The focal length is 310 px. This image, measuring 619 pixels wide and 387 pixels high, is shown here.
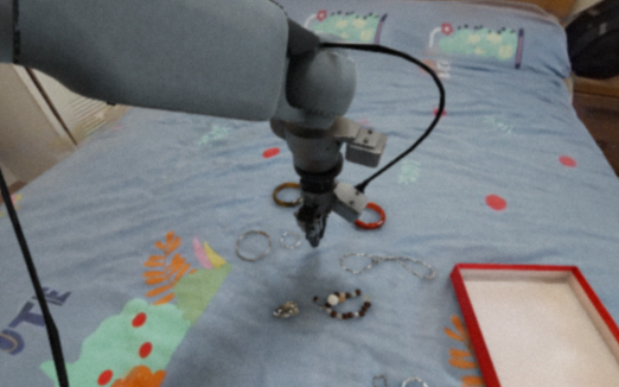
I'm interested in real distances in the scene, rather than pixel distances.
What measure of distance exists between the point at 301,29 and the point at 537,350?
55.4 cm

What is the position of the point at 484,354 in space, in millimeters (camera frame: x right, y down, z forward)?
(250, 230, 435)

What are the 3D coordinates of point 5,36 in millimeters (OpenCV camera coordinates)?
(-151, -78, 151)

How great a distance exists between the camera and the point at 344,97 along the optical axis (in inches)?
12.63

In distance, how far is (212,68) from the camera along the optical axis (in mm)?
221

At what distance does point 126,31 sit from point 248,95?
0.09m

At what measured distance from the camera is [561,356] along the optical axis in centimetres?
45.5

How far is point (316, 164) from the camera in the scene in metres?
0.39

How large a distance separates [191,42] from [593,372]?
64.9 cm

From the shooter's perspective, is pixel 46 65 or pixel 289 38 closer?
pixel 46 65

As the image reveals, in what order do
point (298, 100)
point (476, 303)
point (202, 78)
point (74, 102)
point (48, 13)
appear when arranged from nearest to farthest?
point (48, 13), point (202, 78), point (298, 100), point (476, 303), point (74, 102)

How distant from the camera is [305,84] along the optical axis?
0.30m

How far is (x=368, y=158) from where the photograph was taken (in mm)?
361

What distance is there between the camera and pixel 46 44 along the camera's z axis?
6.36 inches

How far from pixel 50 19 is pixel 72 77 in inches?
1.21

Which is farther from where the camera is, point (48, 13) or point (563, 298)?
point (563, 298)

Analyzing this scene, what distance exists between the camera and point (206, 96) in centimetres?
22.6
